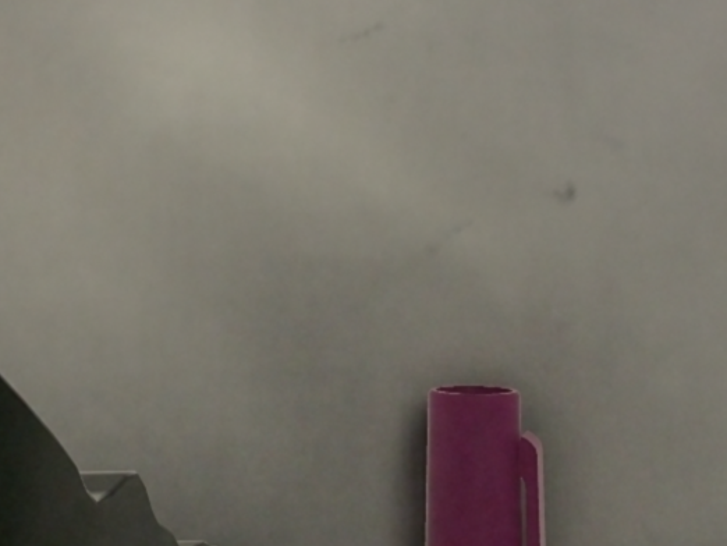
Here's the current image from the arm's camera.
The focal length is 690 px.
**Question:** Work out how far the spot at pixel (524, 465) is from the camera's viewpoint. Tell me briefly.
**Answer:** Roughly 7.7 cm.

**Question:** Find the depth of the spot at pixel (361, 261). Answer in a sentence.
**Answer:** It's about 8.8 cm away.

**Question:** Using depth, how far is the spot at pixel (176, 477) from the spot at pixel (237, 109)? Tell me briefly.
**Answer:** Just about 4.8 cm.

**Question:** distance from camera to the spot at pixel (273, 486)? Answer in a sentence.
**Answer:** The depth is 8.7 cm.

**Question:** Is distance camera to the spot at pixel (350, 230) smaller than 5 cm? (Y/N)
**Answer:** N

**Question:** Quick one: depth of the spot at pixel (237, 109)? Tell me briefly.
**Answer:** Close to 9.0 cm.

**Question:** Say the depth of the spot at pixel (637, 340). Tell me briefly.
**Answer:** 8.6 cm.

**Question:** Tell me the distance from the viewpoint to the spot at pixel (176, 477). Tell me briefly.
**Answer:** Roughly 8.8 cm.

